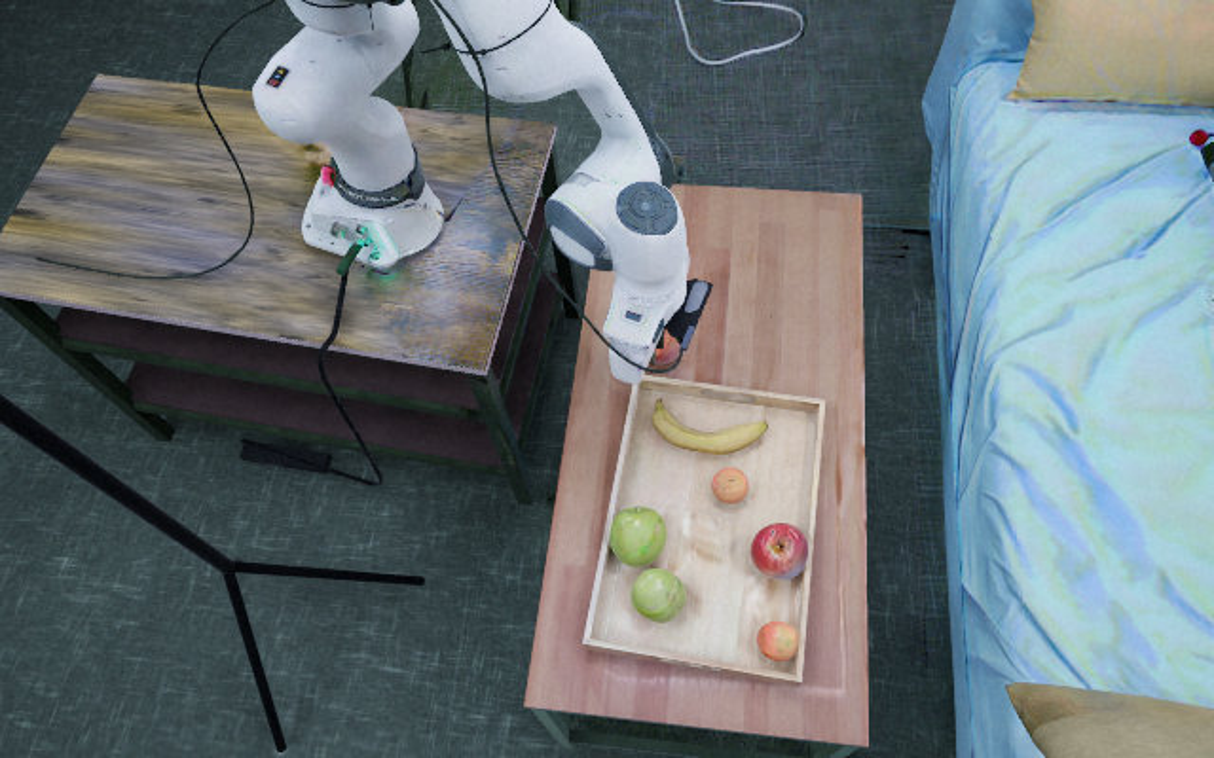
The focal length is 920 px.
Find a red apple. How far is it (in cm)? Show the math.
Position in the image: (778, 544)
Edges: (749, 551), (807, 551)
Size in pixels = 807 - 749 = 58 px
Physical size ~ 7.7 cm
Depth = focal length * physical size / size in pixels = 920 * 7.7 / 58 = 122.1 cm
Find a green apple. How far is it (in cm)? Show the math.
Position in the image: (638, 535)
Edges: (638, 506), (638, 566)
Size in pixels = 566 - 506 = 60 px
Physical size ~ 8.3 cm
Depth = focal length * physical size / size in pixels = 920 * 8.3 / 60 = 127.3 cm
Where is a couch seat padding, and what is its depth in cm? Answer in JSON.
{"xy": [1112, 472], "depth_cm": 134.9}
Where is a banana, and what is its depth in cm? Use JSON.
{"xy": [727, 444], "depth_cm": 135.3}
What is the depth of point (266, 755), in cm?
167.7
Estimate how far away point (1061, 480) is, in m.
1.347
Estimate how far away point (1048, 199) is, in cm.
158.6
